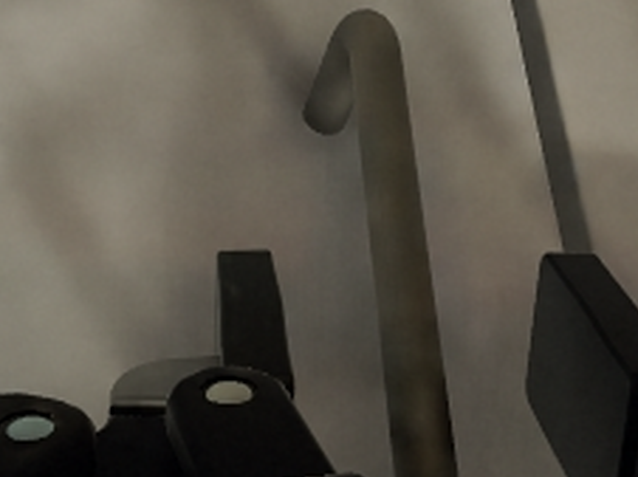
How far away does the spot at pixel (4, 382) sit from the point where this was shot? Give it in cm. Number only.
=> 17.9
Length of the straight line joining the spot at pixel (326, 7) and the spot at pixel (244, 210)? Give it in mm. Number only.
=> 49
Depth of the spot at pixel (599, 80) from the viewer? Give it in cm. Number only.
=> 24.2
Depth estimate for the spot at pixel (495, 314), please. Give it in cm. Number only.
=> 20.6
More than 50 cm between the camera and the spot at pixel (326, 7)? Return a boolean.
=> False
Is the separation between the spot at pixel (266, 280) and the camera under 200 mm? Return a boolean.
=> True
